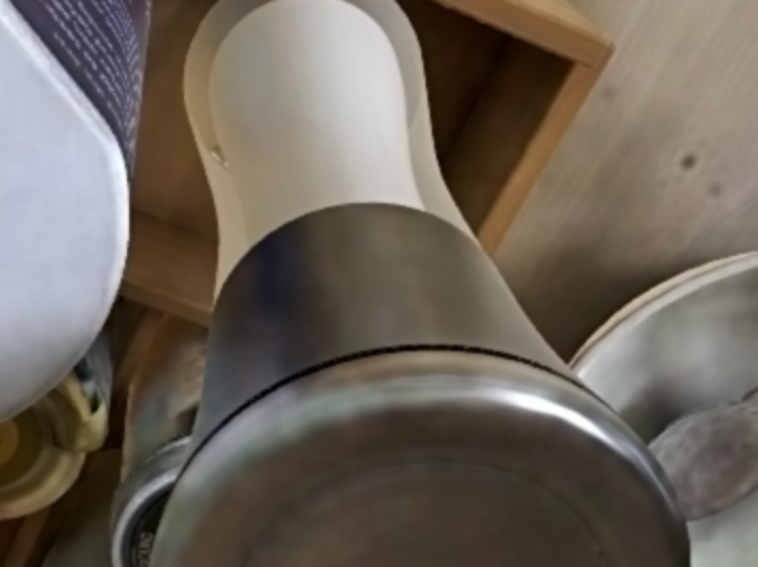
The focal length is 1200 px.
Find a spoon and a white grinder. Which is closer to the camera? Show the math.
Spoon: at (723, 464), depth ≈ 35.8 cm
White grinder: at (284, 60), depth ≈ 24.9 cm
Compare the depths: 24.9 < 35.8
Answer: white grinder
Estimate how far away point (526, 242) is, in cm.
33.9
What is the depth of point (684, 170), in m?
0.329
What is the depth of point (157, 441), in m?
0.279
